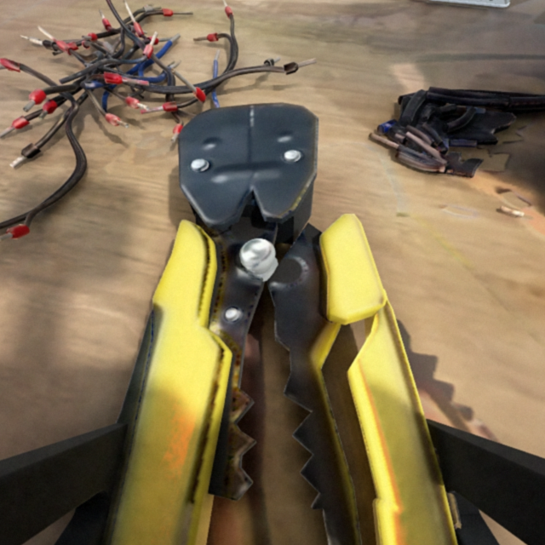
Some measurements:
shift to point the fingers at the spot at pixel (247, 179) (cm; use signs: + is right and down): (-1.0, -6.6)
lateral correction for the spot at pixel (73, 269) (cm; use signs: + is right): -7.5
the spot at pixel (73, 269) offset from the fingertips along pointing direction (cm): 4.3
Hand cam up/down from the tool axis for the spot at pixel (73, 269): up
